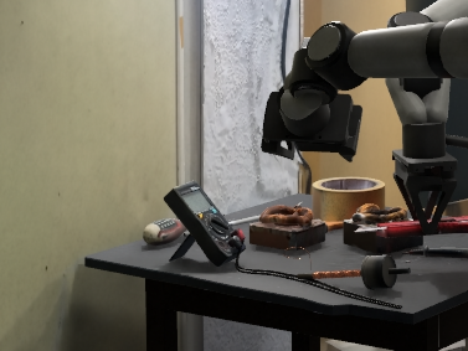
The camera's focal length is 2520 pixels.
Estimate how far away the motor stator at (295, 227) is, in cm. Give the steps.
Actual size: about 10.5 cm
Opposite edges: (249, 227), (325, 227)
Apparent size = 325 - 249 = 76 px
Distance = focal length * actual size / apparent size = 2520 * 10.5 / 76 = 348.2 cm
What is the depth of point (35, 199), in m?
3.37
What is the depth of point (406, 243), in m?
3.44
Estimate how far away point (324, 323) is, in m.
3.30
